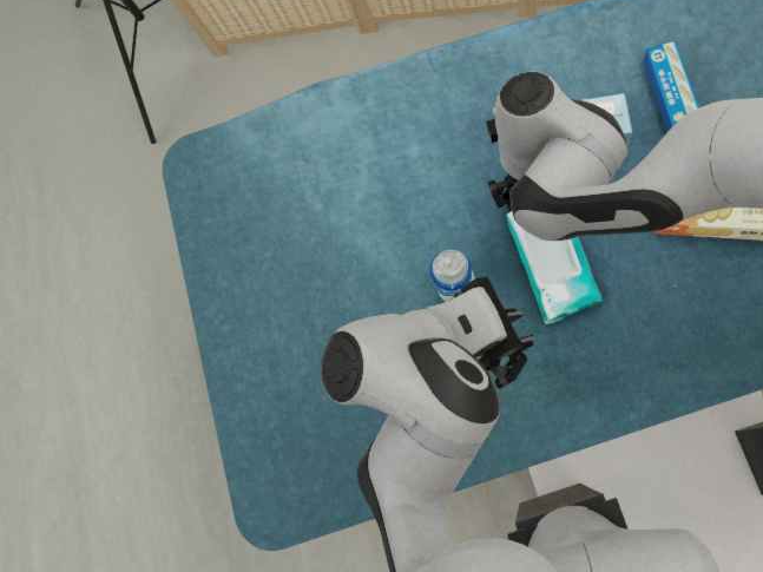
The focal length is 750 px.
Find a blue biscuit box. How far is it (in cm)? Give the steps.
Position in the image: (668, 97)
Edge pixels: (653, 91), (688, 79)
Span in pixels = √((688 - 653)² + (91 - 79)²) = 37 px
Real span ≈ 6.0 cm
Depth = focal length × real span / span in pixels = 750 × 6.0 / 37 = 121.6 cm
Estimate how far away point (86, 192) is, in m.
2.193
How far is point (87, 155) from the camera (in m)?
2.229
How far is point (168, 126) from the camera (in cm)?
223.0
